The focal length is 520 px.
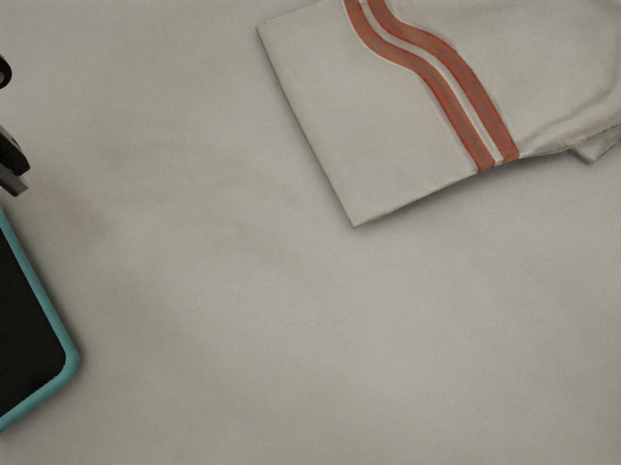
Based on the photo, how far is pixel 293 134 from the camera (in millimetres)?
302

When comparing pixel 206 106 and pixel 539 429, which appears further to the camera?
pixel 206 106

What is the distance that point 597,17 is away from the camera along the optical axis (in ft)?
0.839

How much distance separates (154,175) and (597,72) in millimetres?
237

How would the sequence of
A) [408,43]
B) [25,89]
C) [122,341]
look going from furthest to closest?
[25,89]
[408,43]
[122,341]

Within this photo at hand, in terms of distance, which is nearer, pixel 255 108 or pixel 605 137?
pixel 605 137

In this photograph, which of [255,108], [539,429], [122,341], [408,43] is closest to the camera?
[539,429]

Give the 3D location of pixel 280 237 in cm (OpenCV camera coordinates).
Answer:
(-1.5, 0.3, 27.3)

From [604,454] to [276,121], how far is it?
0.753 ft

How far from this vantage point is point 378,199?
0.264 m

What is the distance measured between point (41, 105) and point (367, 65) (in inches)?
8.47

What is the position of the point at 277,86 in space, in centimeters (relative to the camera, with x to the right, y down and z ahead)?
(-2.1, -8.9, 32.1)

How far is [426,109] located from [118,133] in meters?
0.186

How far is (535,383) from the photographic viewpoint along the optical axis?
223 millimetres

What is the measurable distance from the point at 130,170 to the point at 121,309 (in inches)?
3.39

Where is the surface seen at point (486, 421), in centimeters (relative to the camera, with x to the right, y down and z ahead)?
(7.4, 8.0, 21.9)

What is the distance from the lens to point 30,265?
0.933 ft

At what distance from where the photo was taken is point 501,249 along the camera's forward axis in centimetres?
25.2

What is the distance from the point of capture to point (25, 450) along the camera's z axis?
24.3 cm

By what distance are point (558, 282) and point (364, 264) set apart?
0.294ft

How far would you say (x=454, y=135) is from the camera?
10.33 inches

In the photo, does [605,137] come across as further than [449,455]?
Yes

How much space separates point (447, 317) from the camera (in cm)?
24.2
